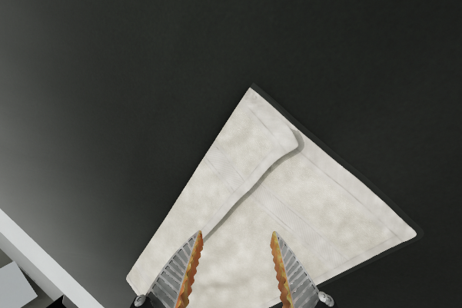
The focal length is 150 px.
Q: in the tool frame, how should the end effector translate to align with point (433,185)? [inches] Return JSON. Count right and up as positive.
Answer: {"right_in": 6.3, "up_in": 1.1}
Question for the scene: gripper goes 3 inches ahead in its facing direction — is point (433,185) still beyond it? Return JSON.
Answer: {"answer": false}
